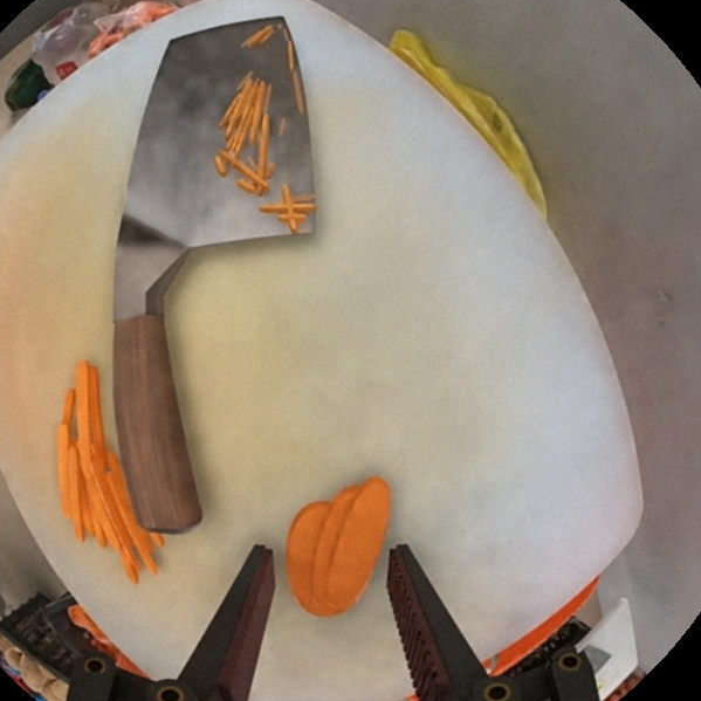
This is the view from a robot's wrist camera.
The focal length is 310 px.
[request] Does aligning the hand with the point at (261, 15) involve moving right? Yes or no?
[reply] No.
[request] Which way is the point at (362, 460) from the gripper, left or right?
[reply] Right.
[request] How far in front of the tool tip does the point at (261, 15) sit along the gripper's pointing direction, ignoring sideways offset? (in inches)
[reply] 0.4 inches.
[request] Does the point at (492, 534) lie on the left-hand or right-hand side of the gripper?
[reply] Right.
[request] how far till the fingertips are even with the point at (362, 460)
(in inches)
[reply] 0.3 inches.
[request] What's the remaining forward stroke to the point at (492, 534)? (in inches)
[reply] 0.3 inches.
